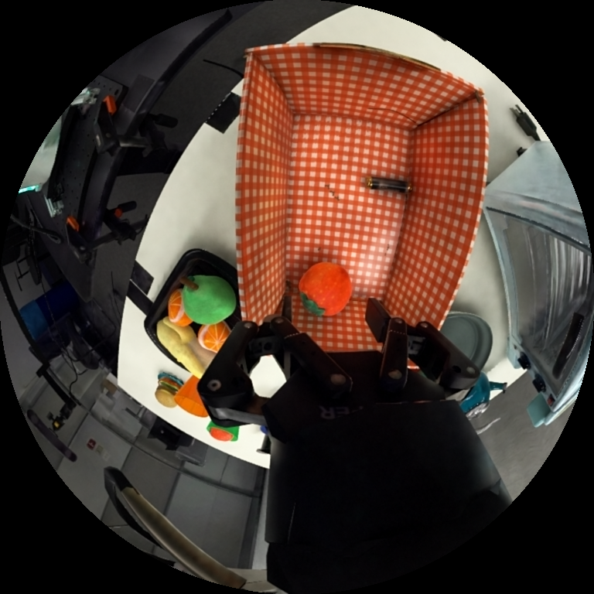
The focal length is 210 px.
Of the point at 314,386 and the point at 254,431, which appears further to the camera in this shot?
the point at 254,431

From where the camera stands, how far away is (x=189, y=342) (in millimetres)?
287

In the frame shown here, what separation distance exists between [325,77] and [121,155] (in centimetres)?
27.5

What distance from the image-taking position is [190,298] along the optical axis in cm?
18.8

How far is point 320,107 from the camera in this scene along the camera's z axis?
138 millimetres

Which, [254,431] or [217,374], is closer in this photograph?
[217,374]

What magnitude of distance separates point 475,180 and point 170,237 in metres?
0.34

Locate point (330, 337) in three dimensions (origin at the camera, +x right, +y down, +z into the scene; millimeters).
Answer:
(34, 41, 205)

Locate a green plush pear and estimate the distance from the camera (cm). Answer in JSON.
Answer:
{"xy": [210, 292], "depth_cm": 19.6}

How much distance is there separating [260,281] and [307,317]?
7.2cm

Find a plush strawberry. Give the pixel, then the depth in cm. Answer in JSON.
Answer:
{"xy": [335, 286], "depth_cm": 19.5}

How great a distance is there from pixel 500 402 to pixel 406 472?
120.9 centimetres

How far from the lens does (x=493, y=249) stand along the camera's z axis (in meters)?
0.20

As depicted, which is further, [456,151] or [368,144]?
[368,144]

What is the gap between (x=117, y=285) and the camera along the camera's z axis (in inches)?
51.32

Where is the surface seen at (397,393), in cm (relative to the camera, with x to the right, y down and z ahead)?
(4.2, 4.1, 7.3)

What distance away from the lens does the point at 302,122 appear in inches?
6.17

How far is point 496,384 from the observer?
0.883 ft

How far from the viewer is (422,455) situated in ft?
0.09
